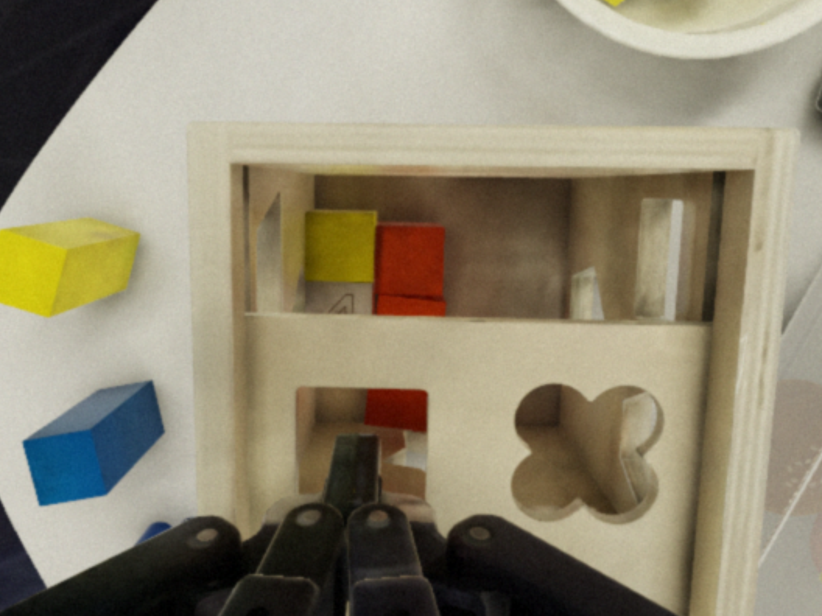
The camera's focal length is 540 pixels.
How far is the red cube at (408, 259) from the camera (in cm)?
22.8
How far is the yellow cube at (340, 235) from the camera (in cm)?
22.8
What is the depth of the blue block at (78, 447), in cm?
24.5
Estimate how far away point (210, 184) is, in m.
0.125
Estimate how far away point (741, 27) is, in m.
0.209
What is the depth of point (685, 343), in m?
0.139
